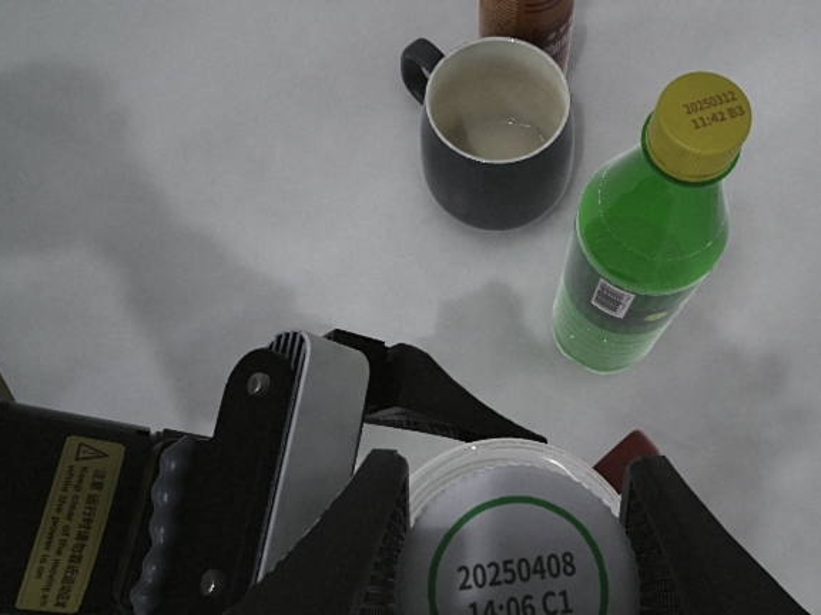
What movement along the gripper's own three axes takes its tips to the dark gray mug at pixel (489, 83), in centimetres?
Answer:
It's 1.3 cm to the left, 0.6 cm up and 39.8 cm forward.
I need the distance between the fingertips and the green soda bottle at pixel (623, 266). Report lengths in centimetres.
Answer:
19.6 cm.
